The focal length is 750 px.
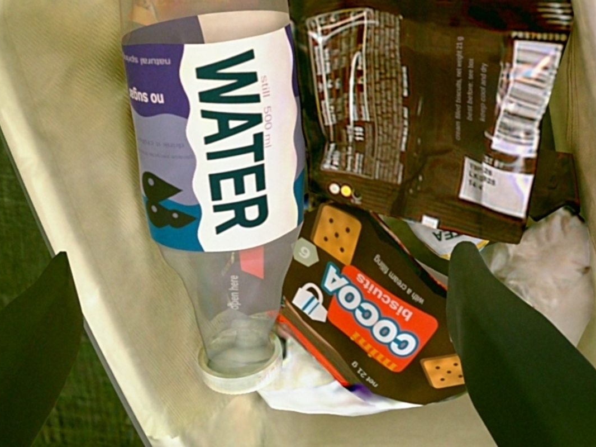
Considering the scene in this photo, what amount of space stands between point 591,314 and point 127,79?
0.790ft

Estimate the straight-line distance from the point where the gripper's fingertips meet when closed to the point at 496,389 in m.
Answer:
0.06

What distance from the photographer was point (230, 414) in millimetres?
392

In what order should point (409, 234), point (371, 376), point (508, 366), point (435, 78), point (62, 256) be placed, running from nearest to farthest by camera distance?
point (508, 366)
point (62, 256)
point (435, 78)
point (371, 376)
point (409, 234)

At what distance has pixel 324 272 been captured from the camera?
0.36 m

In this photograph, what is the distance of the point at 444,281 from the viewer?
35.6cm

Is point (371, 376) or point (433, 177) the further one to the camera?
point (371, 376)

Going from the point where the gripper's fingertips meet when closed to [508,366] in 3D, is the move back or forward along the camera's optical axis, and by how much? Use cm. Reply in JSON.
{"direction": "back", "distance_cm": 4.3}

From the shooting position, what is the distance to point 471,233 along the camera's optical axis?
29.6cm

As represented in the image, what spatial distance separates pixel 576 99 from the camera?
0.29 meters

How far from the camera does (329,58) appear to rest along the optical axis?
0.30m

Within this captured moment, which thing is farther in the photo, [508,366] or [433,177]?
[433,177]

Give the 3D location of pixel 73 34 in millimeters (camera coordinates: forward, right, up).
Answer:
(305, -92, 77)

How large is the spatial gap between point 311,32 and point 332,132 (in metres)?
0.05

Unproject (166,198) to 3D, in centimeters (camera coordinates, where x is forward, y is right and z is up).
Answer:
(30.7, -5.4, 1.0)

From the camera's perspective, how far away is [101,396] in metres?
0.87

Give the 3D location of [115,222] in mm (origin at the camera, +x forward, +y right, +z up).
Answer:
(324, -79, 1)

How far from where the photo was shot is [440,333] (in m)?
0.33

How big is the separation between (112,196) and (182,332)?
80mm

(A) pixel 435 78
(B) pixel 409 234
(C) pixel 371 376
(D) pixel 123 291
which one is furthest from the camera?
(B) pixel 409 234

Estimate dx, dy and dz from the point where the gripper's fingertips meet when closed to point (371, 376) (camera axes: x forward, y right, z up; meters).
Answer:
(0.195, 0.042, -0.059)

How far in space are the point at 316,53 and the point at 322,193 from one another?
66 mm

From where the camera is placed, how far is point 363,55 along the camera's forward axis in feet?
0.98

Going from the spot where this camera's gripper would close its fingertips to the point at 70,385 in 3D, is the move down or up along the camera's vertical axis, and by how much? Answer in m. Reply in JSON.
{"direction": "down", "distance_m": 0.173}

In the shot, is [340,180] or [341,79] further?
[340,180]

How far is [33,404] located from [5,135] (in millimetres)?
169

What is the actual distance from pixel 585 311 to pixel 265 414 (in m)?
0.18
